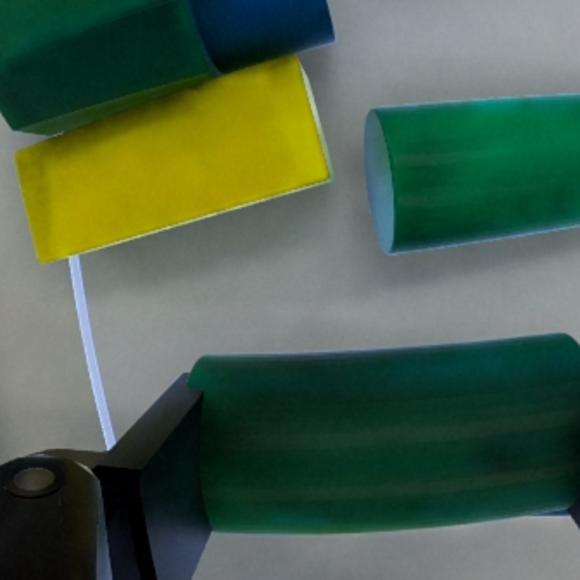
Camera-to-dark green block at (73,69) range?
a: 15 cm
b: 9 cm
Answer: b
What's the depth to the green cylinder at (532,390)?
a: 1 cm
b: 7 cm
c: 4 cm
d: 2 cm
Answer: b
camera to the yellow bar at (163,182) distance pls
a: 17 cm
b: 28 cm
c: 10 cm
d: 6 cm
Answer: c
What's the depth to the surface at (226,435)?
a: 4 cm
b: 2 cm
c: 7 cm
d: 1 cm
Answer: c
Distance of the dark green block at (73,69) relative to the yellow bar at (163,182)?
a: 13 cm
b: 8 cm
c: 3 cm
d: 5 cm
Answer: c
quick check: the surface at (560,418) or the surface at (171,149) closer to cam?
a: the surface at (171,149)
b: the surface at (560,418)
Answer: b
